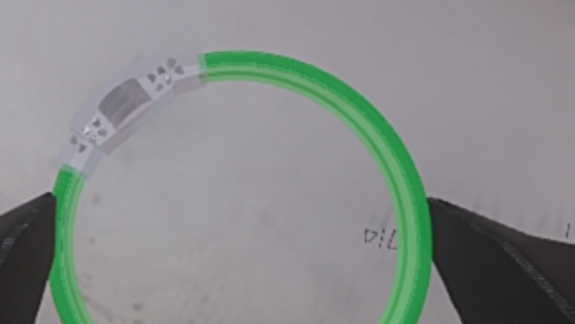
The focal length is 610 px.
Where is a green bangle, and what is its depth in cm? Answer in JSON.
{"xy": [98, 134], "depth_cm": 12.4}
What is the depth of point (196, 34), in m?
0.199
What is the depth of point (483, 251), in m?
0.102
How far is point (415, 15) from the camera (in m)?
0.201
